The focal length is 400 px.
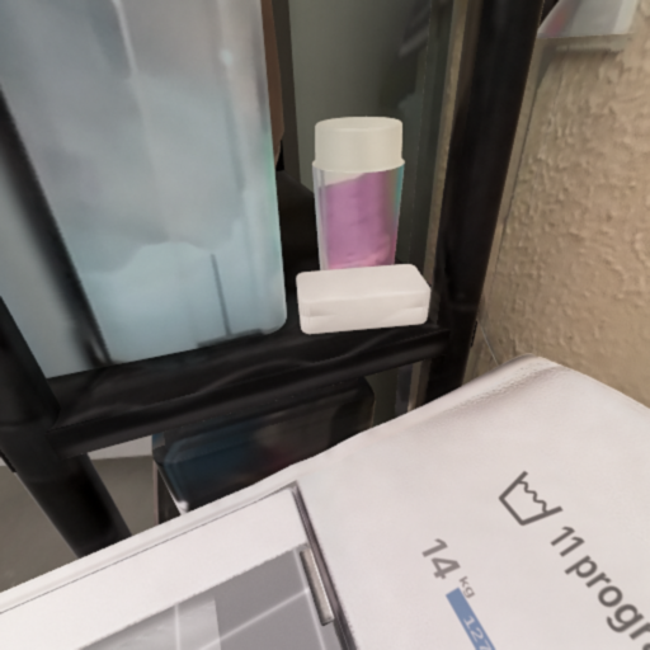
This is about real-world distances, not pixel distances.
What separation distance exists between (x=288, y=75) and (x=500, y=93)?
1.090 meters

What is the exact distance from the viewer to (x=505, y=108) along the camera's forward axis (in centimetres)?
21.3

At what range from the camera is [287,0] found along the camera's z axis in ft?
3.370

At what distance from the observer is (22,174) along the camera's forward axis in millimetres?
194

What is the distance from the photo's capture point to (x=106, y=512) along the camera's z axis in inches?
10.77

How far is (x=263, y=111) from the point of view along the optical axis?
217 mm

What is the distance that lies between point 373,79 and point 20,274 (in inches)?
27.31

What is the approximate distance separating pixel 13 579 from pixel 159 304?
1.441m

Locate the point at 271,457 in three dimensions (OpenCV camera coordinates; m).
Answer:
(-0.052, 0.127, 0.383)

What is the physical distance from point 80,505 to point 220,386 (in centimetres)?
11.8

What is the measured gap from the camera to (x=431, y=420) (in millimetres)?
231

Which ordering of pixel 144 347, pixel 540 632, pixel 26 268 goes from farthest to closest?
pixel 144 347
pixel 26 268
pixel 540 632

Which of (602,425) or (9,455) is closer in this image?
(602,425)

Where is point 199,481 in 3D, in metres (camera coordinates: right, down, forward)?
(-0.114, 0.143, 0.366)

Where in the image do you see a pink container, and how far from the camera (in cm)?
[373, 222], 31.6 cm

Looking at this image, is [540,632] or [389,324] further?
[389,324]

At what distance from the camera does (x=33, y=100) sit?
0.181 m

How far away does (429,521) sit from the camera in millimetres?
188

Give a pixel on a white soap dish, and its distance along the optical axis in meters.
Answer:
[389,315], 0.287 meters
